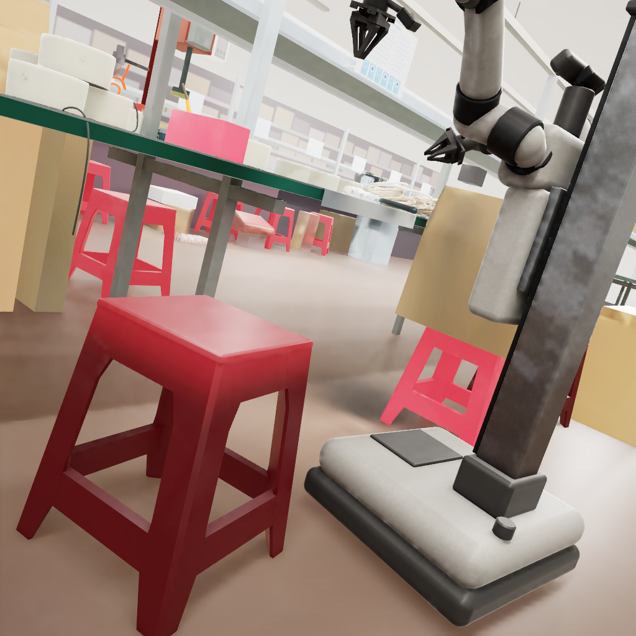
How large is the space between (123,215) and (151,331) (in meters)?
1.81

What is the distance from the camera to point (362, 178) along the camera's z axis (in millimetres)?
3035

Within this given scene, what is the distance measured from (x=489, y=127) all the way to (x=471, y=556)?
0.81 m

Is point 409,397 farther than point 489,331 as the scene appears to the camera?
Yes

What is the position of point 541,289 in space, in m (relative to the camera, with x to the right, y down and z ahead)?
(0.454, -0.059, 1.171)

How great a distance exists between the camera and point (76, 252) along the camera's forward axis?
272.0 centimetres

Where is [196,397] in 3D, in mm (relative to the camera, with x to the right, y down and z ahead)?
(-184, 121, 873)

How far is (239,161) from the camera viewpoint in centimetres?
127.8

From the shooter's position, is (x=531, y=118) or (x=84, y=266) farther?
(x=84, y=266)

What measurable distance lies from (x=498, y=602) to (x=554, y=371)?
18.16 inches

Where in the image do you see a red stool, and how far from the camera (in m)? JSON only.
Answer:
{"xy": [210, 363], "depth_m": 0.863}

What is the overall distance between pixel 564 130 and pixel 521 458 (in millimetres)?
665

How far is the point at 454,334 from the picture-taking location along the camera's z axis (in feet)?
5.93

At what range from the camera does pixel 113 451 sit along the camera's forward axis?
3.813 feet

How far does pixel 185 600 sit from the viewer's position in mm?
930

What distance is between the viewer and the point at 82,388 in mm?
986

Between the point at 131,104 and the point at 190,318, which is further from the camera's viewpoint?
the point at 131,104

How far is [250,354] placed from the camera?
919mm
